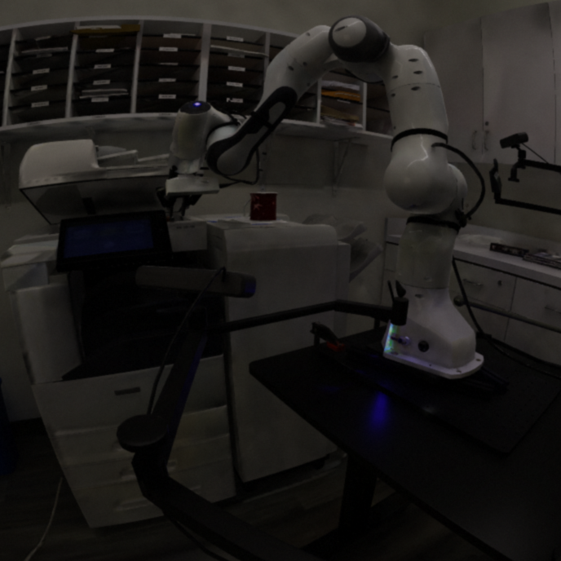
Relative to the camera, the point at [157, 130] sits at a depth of 4.8 ft.
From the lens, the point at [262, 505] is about 3.9 ft away.
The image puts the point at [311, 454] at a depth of 4.1 ft.
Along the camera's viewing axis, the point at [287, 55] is 2.3 ft out.
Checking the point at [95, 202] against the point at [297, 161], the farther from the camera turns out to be the point at [297, 161].
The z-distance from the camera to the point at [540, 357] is 4.1 ft.
